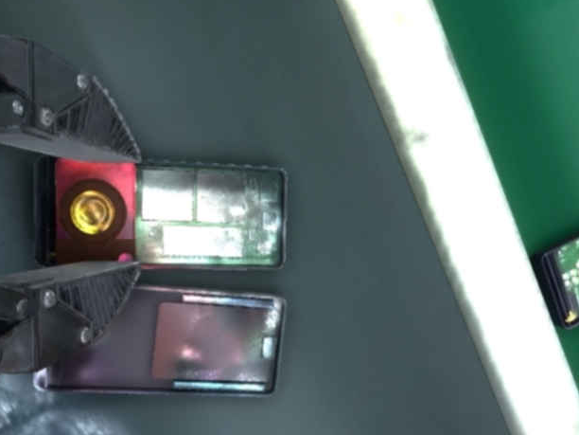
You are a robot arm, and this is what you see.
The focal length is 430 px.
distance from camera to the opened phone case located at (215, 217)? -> 0.204 meters
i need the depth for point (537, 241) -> 0.272 meters
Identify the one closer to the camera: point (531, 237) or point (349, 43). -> point (349, 43)
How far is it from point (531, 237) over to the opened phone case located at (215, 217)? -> 0.192 meters
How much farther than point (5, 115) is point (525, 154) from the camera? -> 0.164 meters
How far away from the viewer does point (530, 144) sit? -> 0.270 meters
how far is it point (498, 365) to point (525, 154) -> 0.124 meters
